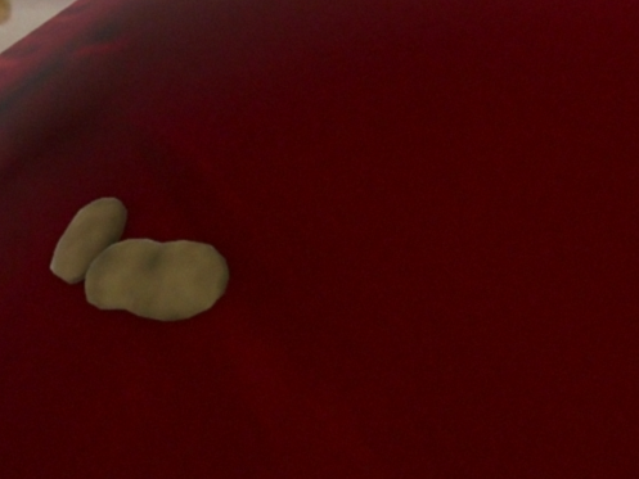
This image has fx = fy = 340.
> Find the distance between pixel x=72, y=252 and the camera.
82 mm
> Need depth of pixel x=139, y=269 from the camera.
73 mm
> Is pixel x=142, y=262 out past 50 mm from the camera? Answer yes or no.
yes
